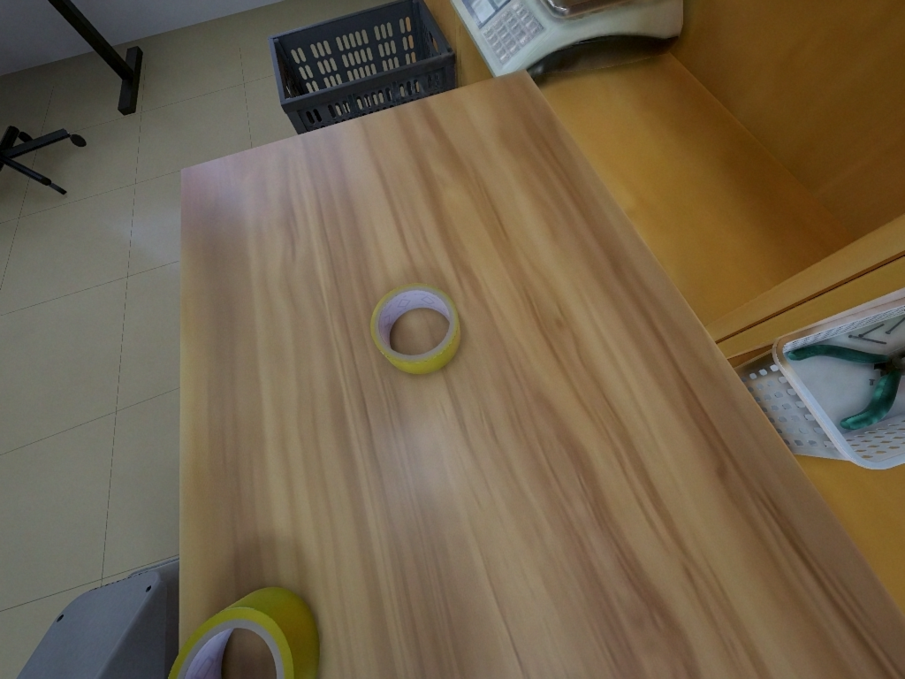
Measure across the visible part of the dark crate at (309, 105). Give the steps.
Physical span ≈ 49.1 cm
Opposite edges: (277, 87), (446, 39)
Span in pixels = √((446 − 277)² + (87 − 39)²) = 176 px
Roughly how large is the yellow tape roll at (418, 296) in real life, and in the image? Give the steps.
Physical span ≈ 10.1 cm
Opposite edges: (385, 295), (450, 359)
Span in pixels = √((450 − 385)² + (359 − 295)²) = 91 px
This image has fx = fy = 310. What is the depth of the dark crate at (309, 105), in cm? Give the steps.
Distance = focal length × physical span ÷ span in pixels = 310 × 49.1 ÷ 176 = 86.5 cm
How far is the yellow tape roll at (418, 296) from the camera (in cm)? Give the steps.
Distance = focal length × physical span ÷ span in pixels = 310 × 10.1 ÷ 91 = 34.4 cm
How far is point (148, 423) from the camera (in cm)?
114.1
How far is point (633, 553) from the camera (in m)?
0.28
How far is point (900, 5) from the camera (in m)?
0.34
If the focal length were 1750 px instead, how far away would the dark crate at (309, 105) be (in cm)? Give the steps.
Distance = focal length × physical span ÷ span in pixels = 1750 × 49.1 ÷ 176 = 488.2 cm
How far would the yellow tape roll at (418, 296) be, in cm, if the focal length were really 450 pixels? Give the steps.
Distance = focal length × physical span ÷ span in pixels = 450 × 10.1 ÷ 91 = 49.9 cm
